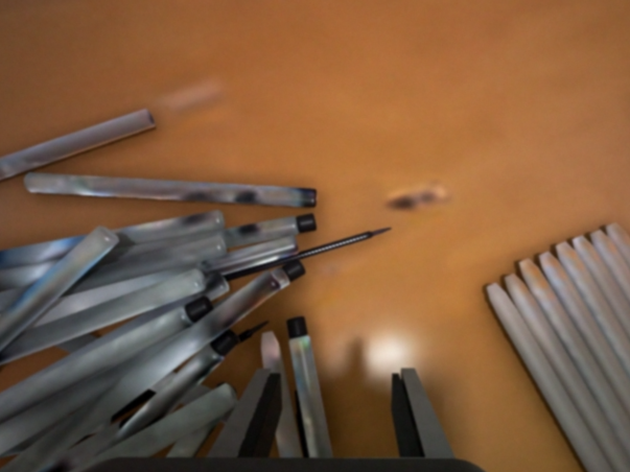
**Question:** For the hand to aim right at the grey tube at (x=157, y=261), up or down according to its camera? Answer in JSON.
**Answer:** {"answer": "up"}

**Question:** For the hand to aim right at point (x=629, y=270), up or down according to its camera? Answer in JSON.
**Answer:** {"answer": "up"}

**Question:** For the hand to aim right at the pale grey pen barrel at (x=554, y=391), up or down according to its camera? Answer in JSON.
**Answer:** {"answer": "down"}

